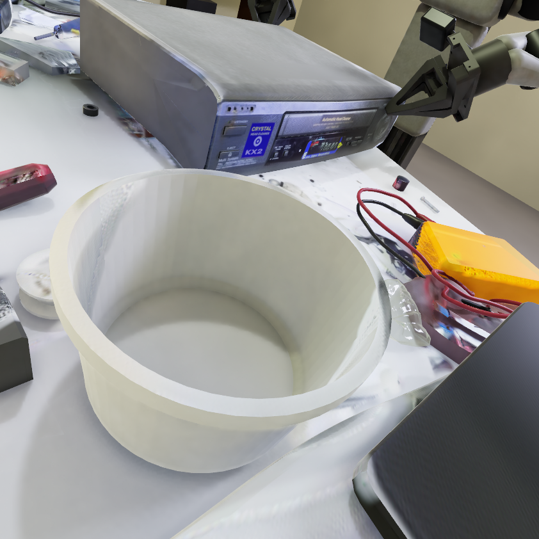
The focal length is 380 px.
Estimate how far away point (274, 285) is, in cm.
25.9
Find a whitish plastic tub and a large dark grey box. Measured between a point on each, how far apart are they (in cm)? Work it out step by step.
Whitish plastic tub: pixel (180, 264), depth ≈ 25.6 cm
Large dark grey box: pixel (269, 119), depth ≈ 36.6 cm
Offset across the image ≈ 15.2 cm
Depth offset = 36.6 - 25.6 = 11.0 cm
Distance = sqrt(offset across the image^2 + depth offset^2) = sqrt(15.2^2 + 11.0^2) = 18.8 cm
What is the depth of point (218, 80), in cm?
33.3
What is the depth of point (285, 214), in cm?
23.5
